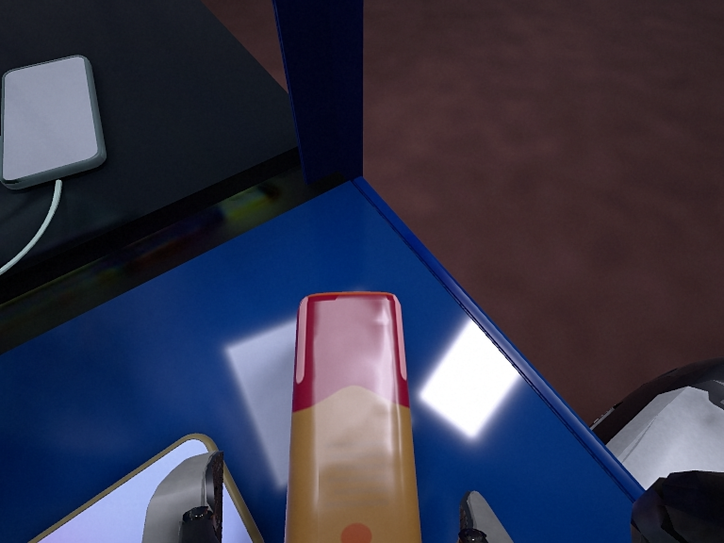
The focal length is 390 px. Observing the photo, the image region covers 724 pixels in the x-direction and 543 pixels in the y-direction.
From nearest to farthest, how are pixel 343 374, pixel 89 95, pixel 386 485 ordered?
pixel 386 485, pixel 343 374, pixel 89 95

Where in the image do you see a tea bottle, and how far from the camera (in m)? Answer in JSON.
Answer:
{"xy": [336, 402], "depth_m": 0.164}

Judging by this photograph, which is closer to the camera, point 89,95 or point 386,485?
point 386,485

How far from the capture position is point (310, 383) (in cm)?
16.8

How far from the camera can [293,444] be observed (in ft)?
0.524

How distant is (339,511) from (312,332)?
0.236 feet

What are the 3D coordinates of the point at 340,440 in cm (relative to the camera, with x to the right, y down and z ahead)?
(-0.9, 6.8, 15.7)

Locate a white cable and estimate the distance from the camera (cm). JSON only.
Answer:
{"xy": [21, 255], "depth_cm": 23.7}

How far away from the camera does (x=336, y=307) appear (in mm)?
185

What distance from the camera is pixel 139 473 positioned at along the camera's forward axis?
0.638 feet

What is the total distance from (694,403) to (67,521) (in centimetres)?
78.9

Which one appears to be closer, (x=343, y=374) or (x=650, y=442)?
(x=343, y=374)

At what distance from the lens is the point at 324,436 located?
15.7 centimetres

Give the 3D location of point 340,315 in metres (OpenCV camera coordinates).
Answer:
(-0.010, 0.021, 0.183)

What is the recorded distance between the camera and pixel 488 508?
0.478 feet

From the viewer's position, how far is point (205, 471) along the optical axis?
13.3 cm

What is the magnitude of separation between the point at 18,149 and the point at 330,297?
12.20 inches

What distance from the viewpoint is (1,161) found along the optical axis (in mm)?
305

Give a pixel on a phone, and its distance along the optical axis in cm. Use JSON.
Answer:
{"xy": [63, 127], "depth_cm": 32.6}

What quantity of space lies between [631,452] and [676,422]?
0.294 ft
